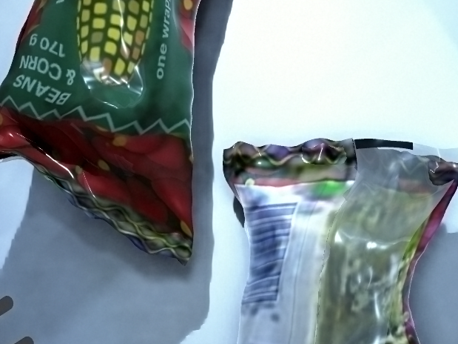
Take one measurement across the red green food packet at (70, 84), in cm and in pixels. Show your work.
Physical span ~ 5.4 cm
Opposite edges: (4, 78), (193, 96)
Span in pixels = sqrt((193 - 4)**2 + (96 - 78)**2) = 190 px
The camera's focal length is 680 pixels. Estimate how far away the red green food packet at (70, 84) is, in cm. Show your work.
Distance from the camera = focal length * physical span / span in pixels = 680 * 5.4 / 190 = 19.3 cm
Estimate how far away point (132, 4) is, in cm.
19.1
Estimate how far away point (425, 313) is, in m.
0.205
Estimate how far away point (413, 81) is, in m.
0.218
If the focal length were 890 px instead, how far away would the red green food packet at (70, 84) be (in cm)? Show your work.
Distance from the camera = focal length * physical span / span in pixels = 890 * 5.4 / 190 = 25.3 cm
